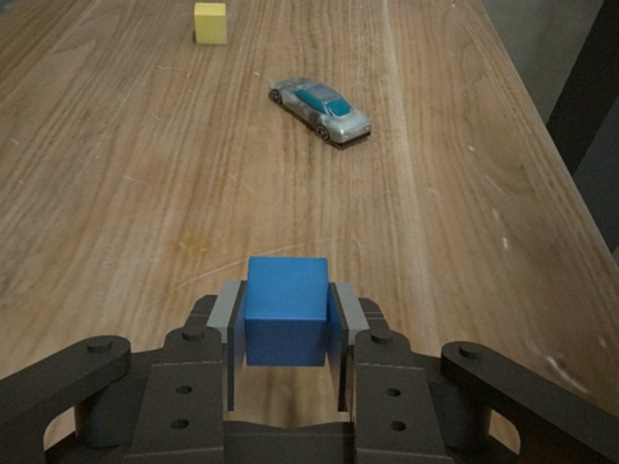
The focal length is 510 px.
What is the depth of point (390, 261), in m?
0.271
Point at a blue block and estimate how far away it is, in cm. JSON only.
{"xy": [285, 304], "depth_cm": 14.9}
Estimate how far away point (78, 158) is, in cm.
31.4
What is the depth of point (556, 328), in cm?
24.7
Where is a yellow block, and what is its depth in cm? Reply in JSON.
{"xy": [207, 27], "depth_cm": 42.6}
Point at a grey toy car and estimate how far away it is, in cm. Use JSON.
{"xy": [327, 103], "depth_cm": 34.3}
